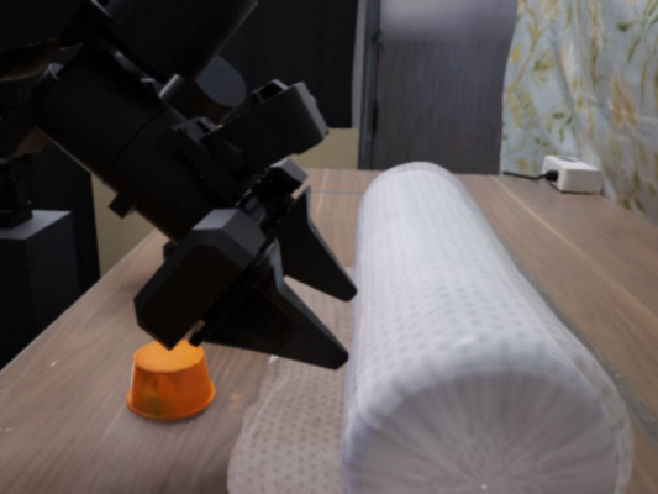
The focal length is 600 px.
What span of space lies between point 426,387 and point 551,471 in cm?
6.4

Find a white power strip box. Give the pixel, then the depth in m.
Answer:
(563, 173), 1.111 m

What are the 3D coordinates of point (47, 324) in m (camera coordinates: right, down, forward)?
(-0.394, 0.108, 0.832)

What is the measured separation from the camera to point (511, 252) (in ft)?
2.53

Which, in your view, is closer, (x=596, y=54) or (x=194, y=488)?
(x=194, y=488)

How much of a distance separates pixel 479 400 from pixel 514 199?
2.842 feet

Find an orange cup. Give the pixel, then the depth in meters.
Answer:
(153,376), 0.396 meters

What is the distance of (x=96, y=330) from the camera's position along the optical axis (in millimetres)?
522

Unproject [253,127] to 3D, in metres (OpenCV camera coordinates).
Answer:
(-0.038, -0.059, 0.298)

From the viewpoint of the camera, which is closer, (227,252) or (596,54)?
(227,252)

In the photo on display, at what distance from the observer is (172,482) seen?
0.34 m

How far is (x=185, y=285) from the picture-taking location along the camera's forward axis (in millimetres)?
252

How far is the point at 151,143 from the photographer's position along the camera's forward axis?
0.30 metres

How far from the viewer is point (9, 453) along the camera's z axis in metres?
0.36

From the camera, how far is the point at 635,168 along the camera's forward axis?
0.95 meters

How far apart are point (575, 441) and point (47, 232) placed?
2.497 ft

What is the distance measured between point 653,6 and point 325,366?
0.76 meters

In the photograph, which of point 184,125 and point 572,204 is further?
point 572,204

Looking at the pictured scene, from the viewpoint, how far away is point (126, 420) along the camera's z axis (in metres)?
0.40
